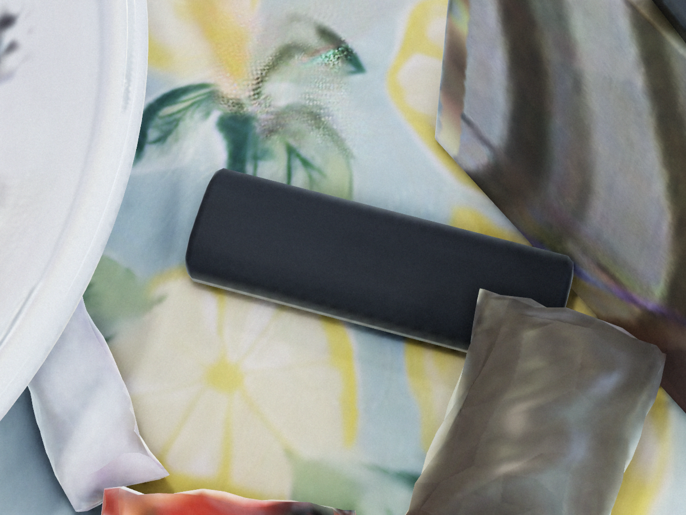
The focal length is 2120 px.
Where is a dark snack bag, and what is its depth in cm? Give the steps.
Pixel: (535, 373)
Edge pixels: (450, 399), (631, 459)
Span in the image = √((631 − 450)² + (459 − 399)²) = 191 px
Real span ≈ 4.4 cm
Depth = focal length × real span / span in the image = 2120 × 4.4 / 191 = 48.8 cm
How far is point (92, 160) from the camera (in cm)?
49.5
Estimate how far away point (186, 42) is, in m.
0.59
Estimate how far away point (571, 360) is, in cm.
48.5
